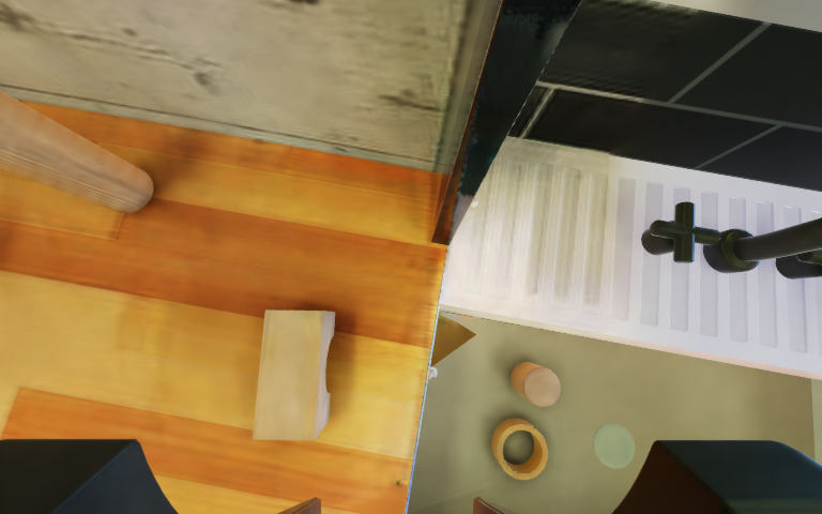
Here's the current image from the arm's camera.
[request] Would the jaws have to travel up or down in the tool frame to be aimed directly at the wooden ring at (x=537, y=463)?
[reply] Down
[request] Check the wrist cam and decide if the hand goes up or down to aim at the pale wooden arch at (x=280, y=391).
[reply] Up
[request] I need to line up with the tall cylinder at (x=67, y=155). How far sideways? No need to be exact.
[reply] Left by 15 centimeters
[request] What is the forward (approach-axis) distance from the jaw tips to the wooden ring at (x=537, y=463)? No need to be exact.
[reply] 10 centimeters
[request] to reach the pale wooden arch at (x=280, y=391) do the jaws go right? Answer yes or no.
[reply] No
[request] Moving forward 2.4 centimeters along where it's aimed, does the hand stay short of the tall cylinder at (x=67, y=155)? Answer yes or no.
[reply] Yes
